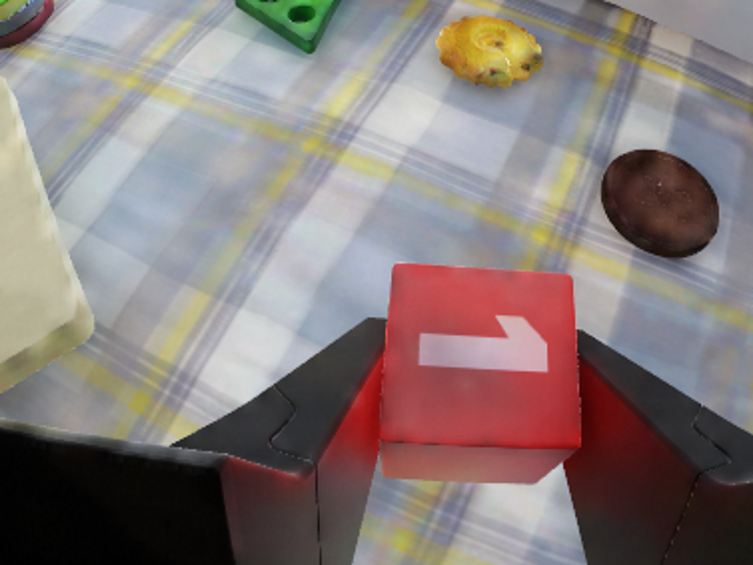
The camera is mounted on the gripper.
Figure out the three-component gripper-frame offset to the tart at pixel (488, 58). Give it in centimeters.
2 right, 4 up, 16 forward

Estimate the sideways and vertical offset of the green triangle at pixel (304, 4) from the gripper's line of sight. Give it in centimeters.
6 left, 6 up

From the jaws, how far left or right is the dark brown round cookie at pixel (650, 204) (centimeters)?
7 right

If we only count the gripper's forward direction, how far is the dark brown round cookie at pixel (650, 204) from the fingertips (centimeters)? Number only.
11

